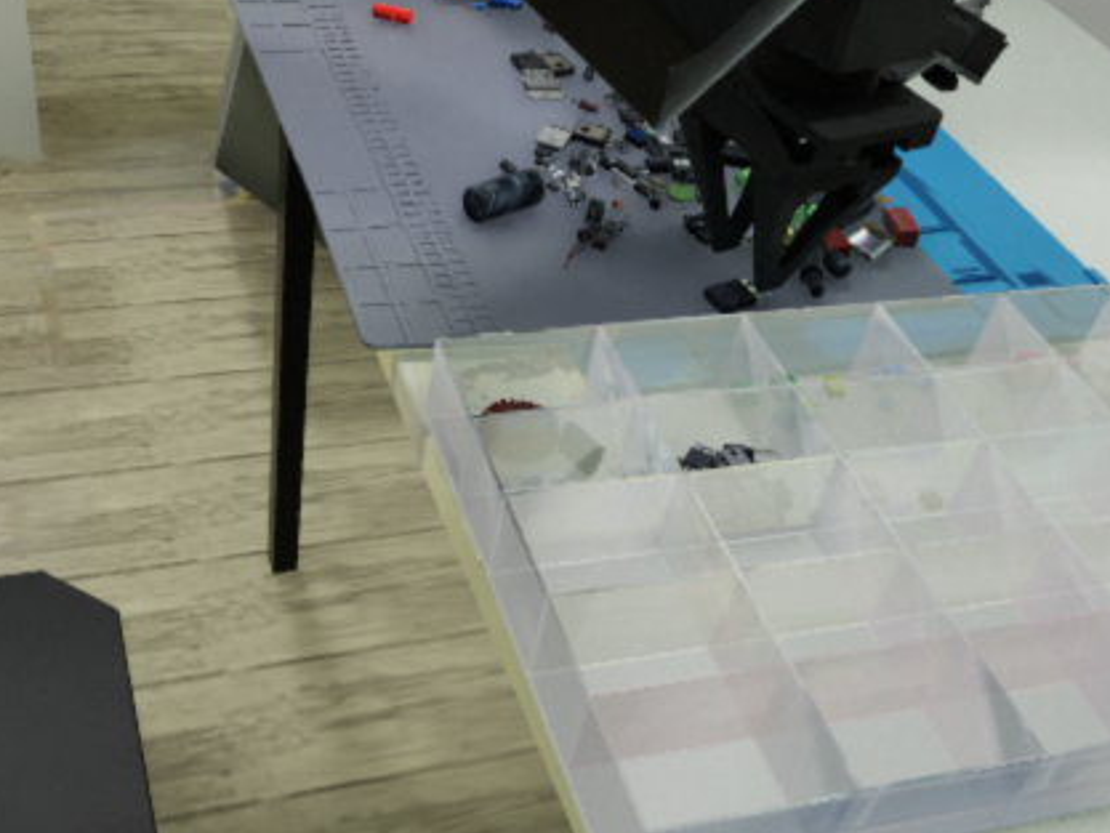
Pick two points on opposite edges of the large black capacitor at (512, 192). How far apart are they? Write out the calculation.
Actual size ≈ 4.3 cm
Opposite edges: (463, 209), (542, 182)
Size in pixels = √((542 - 463)² + (209 - 182)²) = 83 px
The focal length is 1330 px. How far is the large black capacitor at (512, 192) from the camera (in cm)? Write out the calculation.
Depth = focal length × actual size / size in pixels = 1330 × 4.3 / 83 = 68.9 cm
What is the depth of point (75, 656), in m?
1.172
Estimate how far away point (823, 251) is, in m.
0.679
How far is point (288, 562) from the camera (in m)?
1.591
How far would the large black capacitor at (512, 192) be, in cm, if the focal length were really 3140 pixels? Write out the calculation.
Depth = focal length × actual size / size in pixels = 3140 × 4.3 / 83 = 162.7 cm
